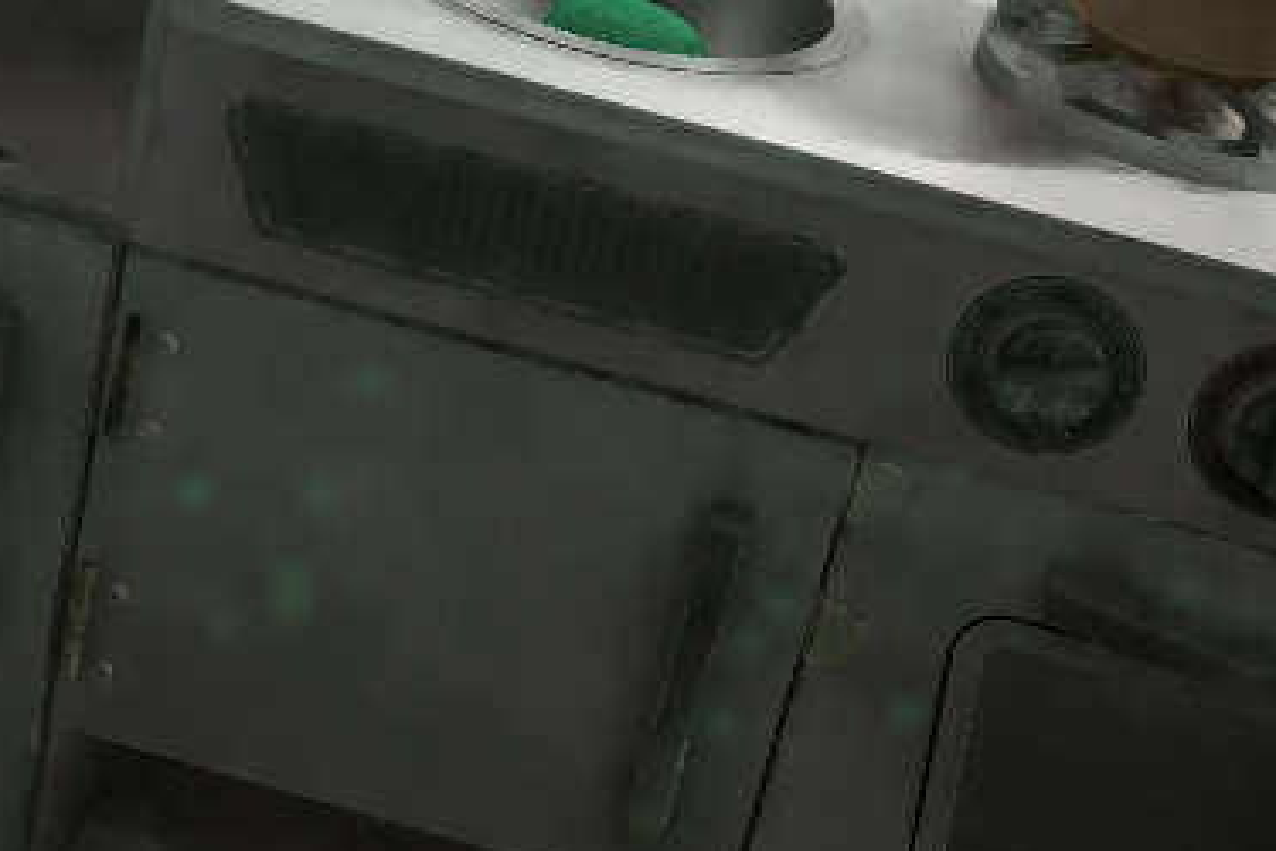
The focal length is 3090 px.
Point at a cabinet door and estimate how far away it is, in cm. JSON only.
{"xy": [253, 505], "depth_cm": 101.1}
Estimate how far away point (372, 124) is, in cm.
95.0
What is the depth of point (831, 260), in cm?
93.4
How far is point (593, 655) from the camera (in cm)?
101.0
